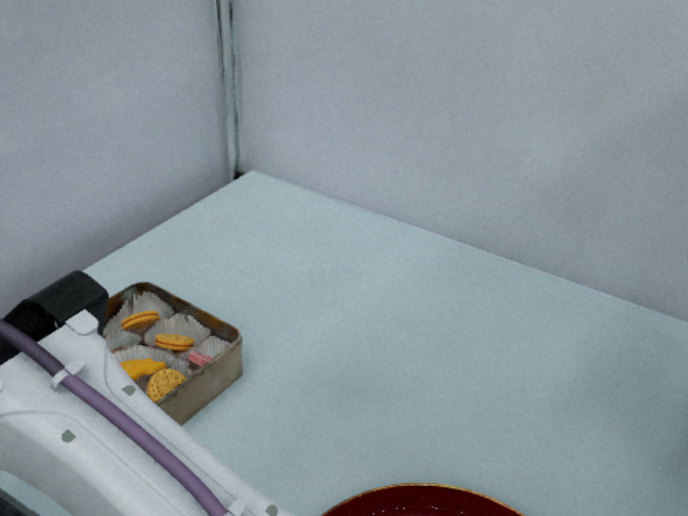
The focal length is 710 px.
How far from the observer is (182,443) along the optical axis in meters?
0.320

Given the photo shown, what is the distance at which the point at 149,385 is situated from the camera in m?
0.817

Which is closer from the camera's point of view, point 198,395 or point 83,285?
point 83,285

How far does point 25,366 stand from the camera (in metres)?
0.320

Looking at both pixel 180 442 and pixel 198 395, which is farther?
pixel 198 395

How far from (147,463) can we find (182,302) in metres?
0.618

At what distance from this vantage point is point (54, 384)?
0.313 m

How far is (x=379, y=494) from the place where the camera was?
719mm

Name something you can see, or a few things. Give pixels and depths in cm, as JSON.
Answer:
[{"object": "metal cookie box", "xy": [201, 385], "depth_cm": 81.5}, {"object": "paper cup", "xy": [194, 332], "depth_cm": 92.9}]

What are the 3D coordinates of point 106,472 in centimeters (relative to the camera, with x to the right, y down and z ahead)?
(-9.9, 9.0, 30.1)

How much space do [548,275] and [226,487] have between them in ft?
2.849

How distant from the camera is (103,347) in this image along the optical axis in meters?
0.340

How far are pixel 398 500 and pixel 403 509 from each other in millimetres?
12

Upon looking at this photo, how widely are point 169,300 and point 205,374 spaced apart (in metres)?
0.156

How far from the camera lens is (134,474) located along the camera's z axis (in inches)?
11.95

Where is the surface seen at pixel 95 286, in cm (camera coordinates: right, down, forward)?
(-12.4, 1.4, 35.7)

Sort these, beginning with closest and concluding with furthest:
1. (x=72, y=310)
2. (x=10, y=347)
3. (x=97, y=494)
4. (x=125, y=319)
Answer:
(x=97, y=494)
(x=72, y=310)
(x=10, y=347)
(x=125, y=319)

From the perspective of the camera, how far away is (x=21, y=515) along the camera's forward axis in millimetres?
731
